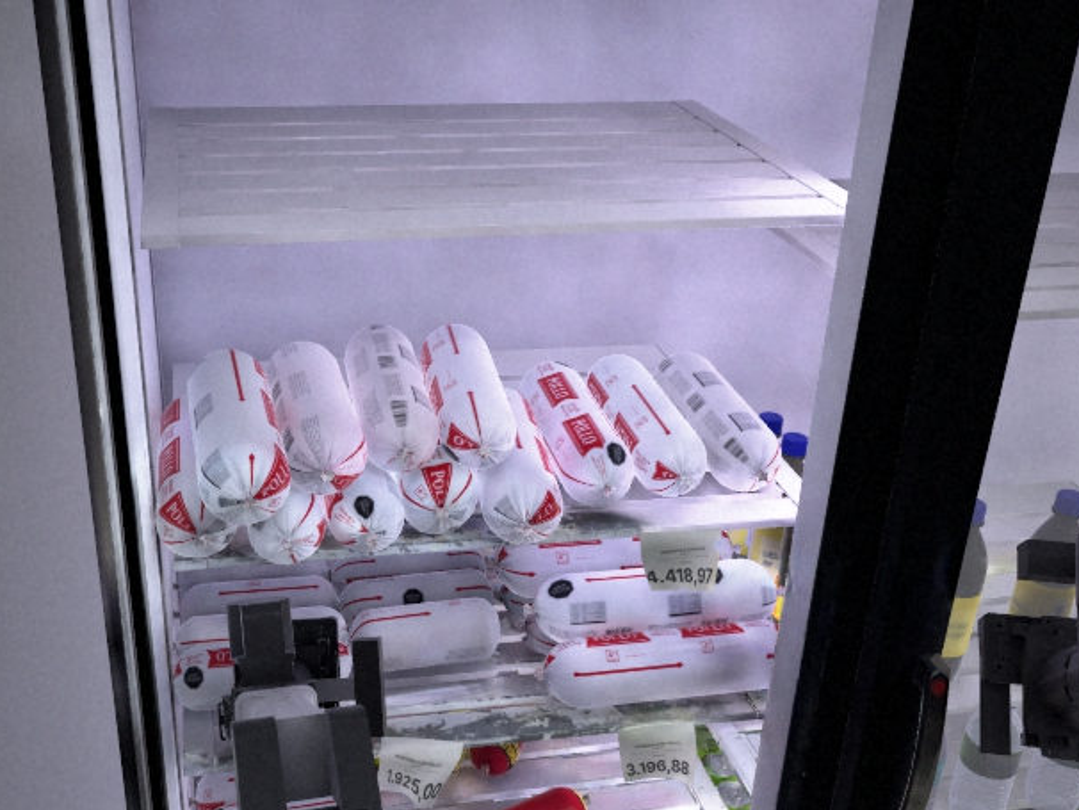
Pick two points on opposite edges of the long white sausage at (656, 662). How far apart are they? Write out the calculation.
True span ≈ 7.3 cm
Endpoints: (653, 630), (660, 699)
Span in the image = √((660 - 653)² + (699 - 630)²) = 69 px
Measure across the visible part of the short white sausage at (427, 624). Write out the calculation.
True span ≈ 6.9 cm
Endpoints: (425, 603), (432, 665)
Span in the image = √((432 - 425)² + (665 - 603)²) = 62 px
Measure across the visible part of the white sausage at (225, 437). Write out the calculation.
True span ≈ 7.5 cm
Endpoints: (194, 442), (279, 431)
Span in the image = √((279 - 194)² + (442 - 431)²) = 86 px
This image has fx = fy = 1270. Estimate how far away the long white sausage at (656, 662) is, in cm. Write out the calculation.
Distance = focal length · true span / span in the image = 1270 · 7.3 / 69 = 134.4 cm
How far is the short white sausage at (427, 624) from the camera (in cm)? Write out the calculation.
Distance = focal length · true span / span in the image = 1270 · 6.9 / 62 = 141.3 cm
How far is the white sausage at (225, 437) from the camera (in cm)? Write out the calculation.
Distance = focal length · true span / span in the image = 1270 · 7.5 / 86 = 110.8 cm
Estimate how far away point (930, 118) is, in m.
1.03
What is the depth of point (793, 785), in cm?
132.1
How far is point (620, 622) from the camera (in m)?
1.36
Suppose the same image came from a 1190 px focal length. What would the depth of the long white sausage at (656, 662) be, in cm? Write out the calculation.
Distance = focal length · true span / span in the image = 1190 · 7.3 / 69 = 125.9 cm
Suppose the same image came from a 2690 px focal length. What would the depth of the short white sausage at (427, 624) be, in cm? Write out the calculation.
Distance = focal length · true span / span in the image = 2690 · 6.9 / 62 = 299.4 cm
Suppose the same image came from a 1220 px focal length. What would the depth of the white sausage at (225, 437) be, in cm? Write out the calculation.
Distance = focal length · true span / span in the image = 1220 · 7.5 / 86 = 106.4 cm
